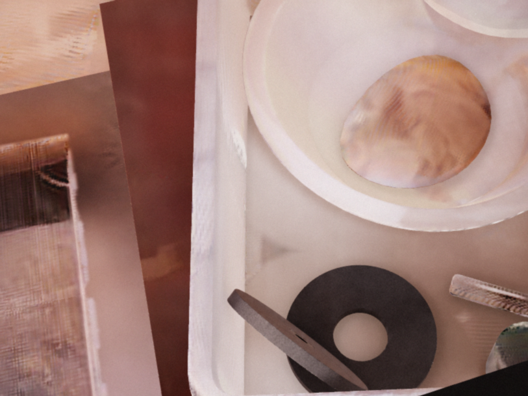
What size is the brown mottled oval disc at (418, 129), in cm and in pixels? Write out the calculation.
Real span ≈ 13.6 cm
Opposite edges: (375, 81), (458, 173)
Span in the image = √((458 - 375)² + (173 - 81)²) = 124 px
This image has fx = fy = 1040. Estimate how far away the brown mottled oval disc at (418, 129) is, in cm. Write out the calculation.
Distance = focal length × real span / span in the image = 1040 × 13.6 / 124 = 114.1 cm
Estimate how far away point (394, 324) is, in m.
1.016
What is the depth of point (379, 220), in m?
0.940
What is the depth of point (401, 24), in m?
1.149
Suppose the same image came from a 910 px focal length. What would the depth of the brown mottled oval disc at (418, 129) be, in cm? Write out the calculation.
Distance = focal length × real span / span in the image = 910 × 13.6 / 124 = 99.8 cm
